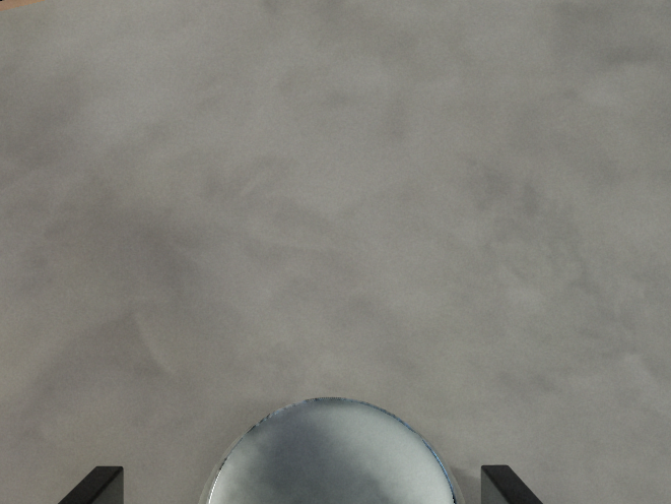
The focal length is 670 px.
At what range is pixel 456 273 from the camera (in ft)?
0.88

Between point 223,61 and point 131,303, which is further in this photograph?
point 223,61

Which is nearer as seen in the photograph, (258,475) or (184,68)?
(258,475)

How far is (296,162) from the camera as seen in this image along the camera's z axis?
11.60 inches

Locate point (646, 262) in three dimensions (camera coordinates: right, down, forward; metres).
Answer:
(0.124, 0.004, 0.271)

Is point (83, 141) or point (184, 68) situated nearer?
point (83, 141)

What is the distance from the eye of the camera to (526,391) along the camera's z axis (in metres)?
0.24

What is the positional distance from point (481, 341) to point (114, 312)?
142 millimetres

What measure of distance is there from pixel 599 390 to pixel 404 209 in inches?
4.03

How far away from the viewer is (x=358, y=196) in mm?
286

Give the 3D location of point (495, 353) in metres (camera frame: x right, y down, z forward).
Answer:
(0.060, 0.038, 0.252)

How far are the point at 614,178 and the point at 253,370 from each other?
175 mm

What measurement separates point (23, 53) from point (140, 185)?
4.14 inches

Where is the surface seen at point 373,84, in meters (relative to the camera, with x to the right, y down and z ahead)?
(0.018, -0.079, 0.317)

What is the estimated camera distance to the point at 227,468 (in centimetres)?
16.9

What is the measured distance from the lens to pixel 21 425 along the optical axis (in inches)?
9.29

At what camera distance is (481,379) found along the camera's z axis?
247mm

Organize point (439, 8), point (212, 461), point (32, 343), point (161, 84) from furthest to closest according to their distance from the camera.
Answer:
point (439, 8)
point (161, 84)
point (32, 343)
point (212, 461)

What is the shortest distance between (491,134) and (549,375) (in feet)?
0.37

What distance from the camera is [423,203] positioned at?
0.933 ft

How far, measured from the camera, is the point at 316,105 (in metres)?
0.31

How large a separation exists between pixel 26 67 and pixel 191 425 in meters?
0.20

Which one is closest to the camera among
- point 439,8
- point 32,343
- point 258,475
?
point 258,475
